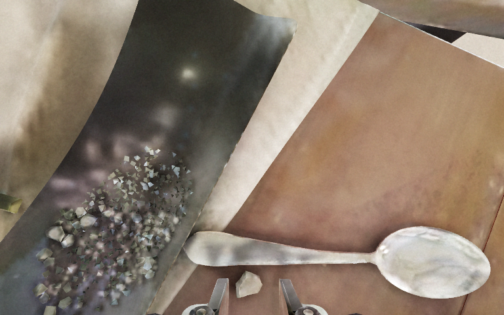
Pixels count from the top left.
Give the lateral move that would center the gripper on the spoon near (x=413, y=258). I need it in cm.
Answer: Right: 11.4 cm
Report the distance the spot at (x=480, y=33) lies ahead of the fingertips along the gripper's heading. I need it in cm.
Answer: About 10.3 cm
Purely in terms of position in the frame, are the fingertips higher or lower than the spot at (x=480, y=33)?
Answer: Lower
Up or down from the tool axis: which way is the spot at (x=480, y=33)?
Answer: Up
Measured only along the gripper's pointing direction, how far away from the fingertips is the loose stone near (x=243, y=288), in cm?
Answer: About 0.6 cm
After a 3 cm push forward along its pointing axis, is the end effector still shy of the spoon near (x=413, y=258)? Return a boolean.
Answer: False
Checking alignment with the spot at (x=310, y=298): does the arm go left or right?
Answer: Right
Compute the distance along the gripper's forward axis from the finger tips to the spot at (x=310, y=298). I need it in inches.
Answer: About 0.6 in
